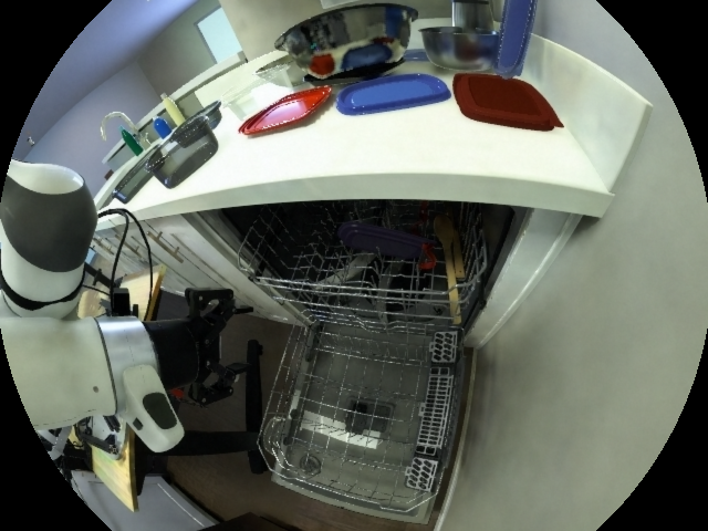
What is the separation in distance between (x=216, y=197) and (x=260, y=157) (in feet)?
0.296

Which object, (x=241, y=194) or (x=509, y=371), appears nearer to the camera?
(x=241, y=194)

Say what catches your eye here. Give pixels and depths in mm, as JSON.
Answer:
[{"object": "dark red lid", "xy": [498, 101], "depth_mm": 253}, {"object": "grey cutlery basket", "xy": [428, 445], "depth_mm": 488}, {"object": "shiny steel mixing bowl", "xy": [326, 32], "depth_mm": 258}, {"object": "dark grey container", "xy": [190, 153], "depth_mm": 348}, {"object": "blue lid", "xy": [399, 96], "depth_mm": 323}]

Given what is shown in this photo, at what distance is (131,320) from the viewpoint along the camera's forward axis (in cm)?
15.2

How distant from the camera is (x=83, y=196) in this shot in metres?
0.102

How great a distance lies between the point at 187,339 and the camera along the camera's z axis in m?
0.198

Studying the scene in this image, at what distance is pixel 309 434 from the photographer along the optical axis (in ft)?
2.466

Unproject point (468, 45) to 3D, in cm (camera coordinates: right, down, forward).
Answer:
(21.4, -41.1, 29.7)

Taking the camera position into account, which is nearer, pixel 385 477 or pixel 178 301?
pixel 385 477

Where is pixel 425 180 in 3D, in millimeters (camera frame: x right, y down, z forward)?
(70, -83, 227)

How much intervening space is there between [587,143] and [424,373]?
81.9 cm

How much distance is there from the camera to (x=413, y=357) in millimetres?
838

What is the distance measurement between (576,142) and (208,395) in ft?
1.830

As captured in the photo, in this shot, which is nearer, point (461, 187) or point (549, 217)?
point (461, 187)

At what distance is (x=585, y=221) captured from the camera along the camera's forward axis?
21.4 cm

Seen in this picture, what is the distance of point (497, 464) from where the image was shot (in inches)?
13.46

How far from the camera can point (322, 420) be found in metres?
0.773

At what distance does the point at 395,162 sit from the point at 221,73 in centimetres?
96.7
